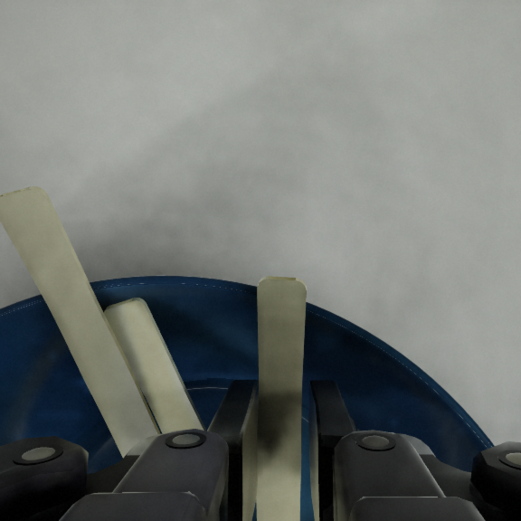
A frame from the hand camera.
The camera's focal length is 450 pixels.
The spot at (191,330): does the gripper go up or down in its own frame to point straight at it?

up

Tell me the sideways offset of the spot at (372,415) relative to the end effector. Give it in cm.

right 2.3

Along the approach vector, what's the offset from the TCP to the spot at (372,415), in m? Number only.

0.012

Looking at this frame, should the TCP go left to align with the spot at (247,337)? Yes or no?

Yes

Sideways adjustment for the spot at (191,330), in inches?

left 1.0

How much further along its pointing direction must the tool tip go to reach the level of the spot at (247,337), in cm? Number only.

0.9

